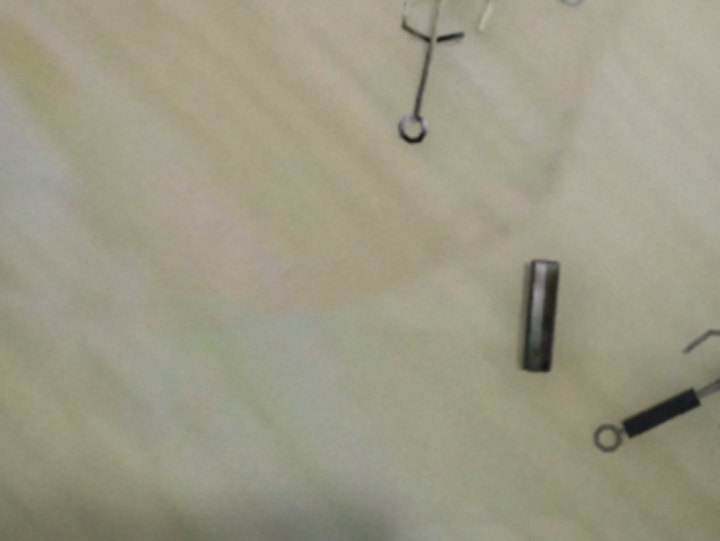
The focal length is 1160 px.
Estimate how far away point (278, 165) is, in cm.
17.5
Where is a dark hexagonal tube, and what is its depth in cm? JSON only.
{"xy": [546, 288], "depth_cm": 17.1}
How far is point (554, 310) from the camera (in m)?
0.173
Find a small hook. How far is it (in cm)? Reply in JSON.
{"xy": [636, 423], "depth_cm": 17.5}
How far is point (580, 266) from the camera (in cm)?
17.7
